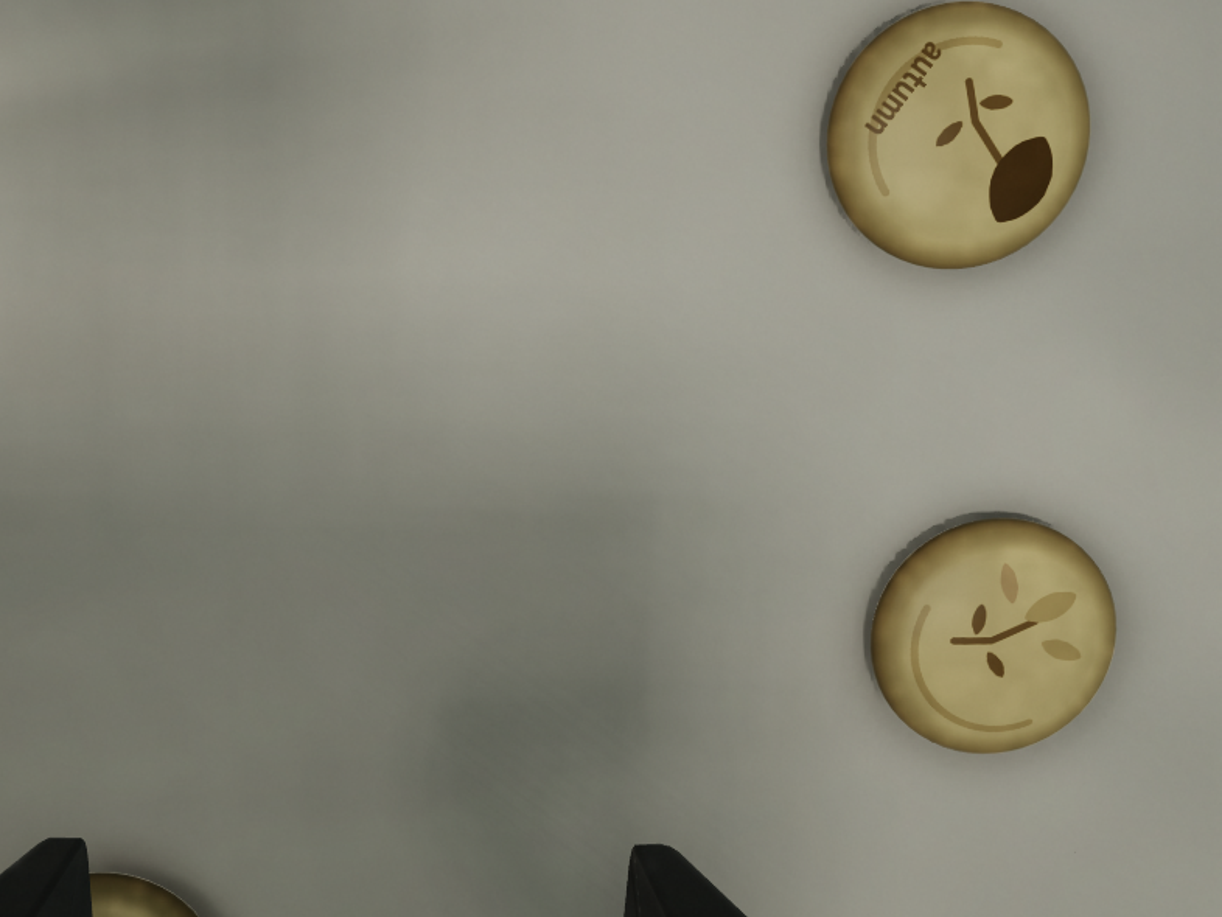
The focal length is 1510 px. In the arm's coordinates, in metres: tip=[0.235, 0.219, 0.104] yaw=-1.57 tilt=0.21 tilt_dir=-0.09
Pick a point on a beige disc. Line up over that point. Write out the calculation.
Beige disc: pixel (1022, 620)
Spot straight below the gripper: (361, 684)
Offset right in the picture ~ 0.065 m
Offset up in the picture ~ 0.009 m
Picture right, in the arm's axes = (cos(yaw), sin(yaw)) = (cos(-1.57), sin(-1.57)) = (0.001, -1.000)
Picture up, in the arm's axes = (-sin(yaw), cos(yaw)) = (1.000, 0.001)
Move = offset right * picture right + offset up * picture up = 0.065 * (0.001, -1.000) + 0.009 * (1.000, 0.001) = (0.009, -0.065) m
Goal = tip + move = (0.235, 0.219) + (0.009, -0.065) = (0.244, 0.154) m
Length of the move = sqrt(0.009**2 + (-0.065)**2) = 0.066 m
Lined up before the move (within 0.02 m)? 0.066 >= 0.02, so no
